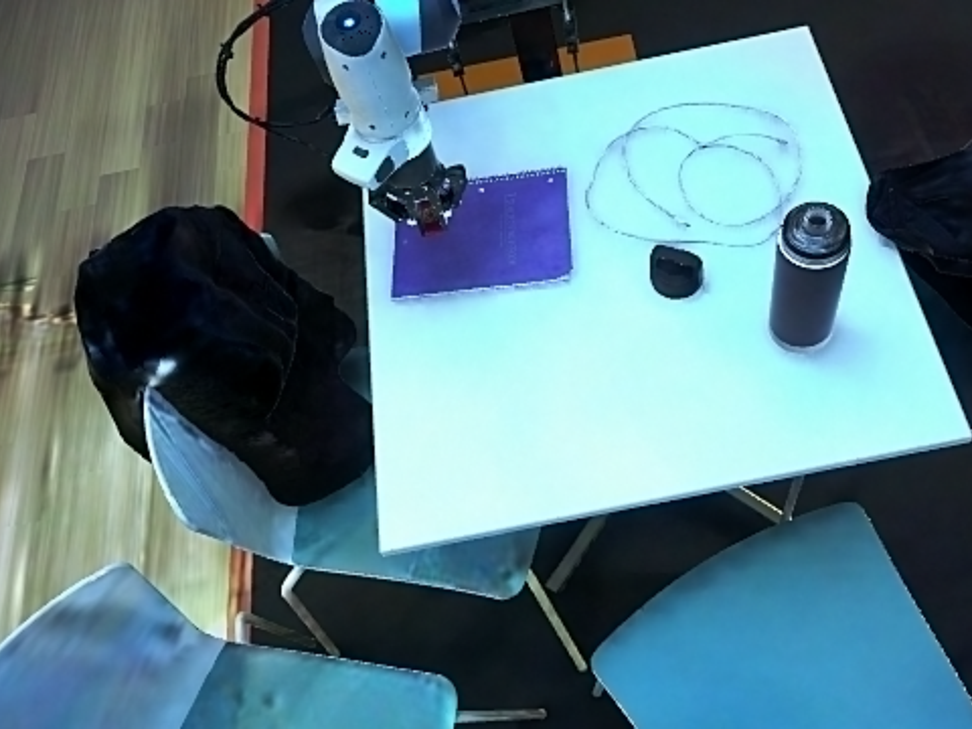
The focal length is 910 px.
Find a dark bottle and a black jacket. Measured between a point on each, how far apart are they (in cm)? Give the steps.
Dark bottle: pixel (817, 298), depth ≈ 109.3 cm
Black jacket: pixel (276, 337), depth ≈ 130.1 cm
Offset in the image plane ≈ 72.0 cm
Depth offset = 130.1 − 109.3 = 20.8 cm
Straight-line distance = √(offset in the image plane² + depth offset²) = √(72.0² + 20.8²) = 74.9 cm
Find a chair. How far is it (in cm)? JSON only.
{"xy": [250, 519], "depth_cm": 137.4}
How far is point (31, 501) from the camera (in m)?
2.095
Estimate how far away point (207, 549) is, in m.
1.985
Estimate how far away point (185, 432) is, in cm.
127.4
